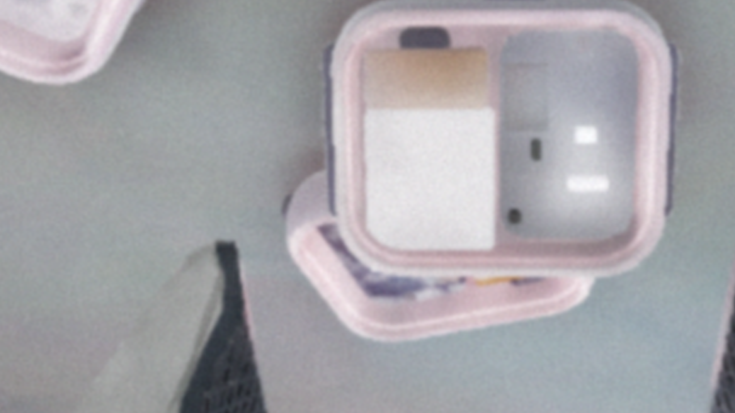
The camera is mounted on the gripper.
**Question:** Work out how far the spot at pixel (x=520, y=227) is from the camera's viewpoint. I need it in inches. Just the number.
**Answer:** 5.7

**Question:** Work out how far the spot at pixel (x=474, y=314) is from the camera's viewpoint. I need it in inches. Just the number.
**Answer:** 7.1

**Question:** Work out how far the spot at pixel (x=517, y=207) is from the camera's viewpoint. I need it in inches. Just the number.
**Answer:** 5.7

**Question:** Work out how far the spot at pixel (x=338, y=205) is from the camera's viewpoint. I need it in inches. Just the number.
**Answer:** 5.5

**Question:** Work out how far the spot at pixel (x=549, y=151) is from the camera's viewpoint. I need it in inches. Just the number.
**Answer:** 5.6

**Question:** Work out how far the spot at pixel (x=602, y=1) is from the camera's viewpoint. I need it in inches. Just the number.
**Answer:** 5.2

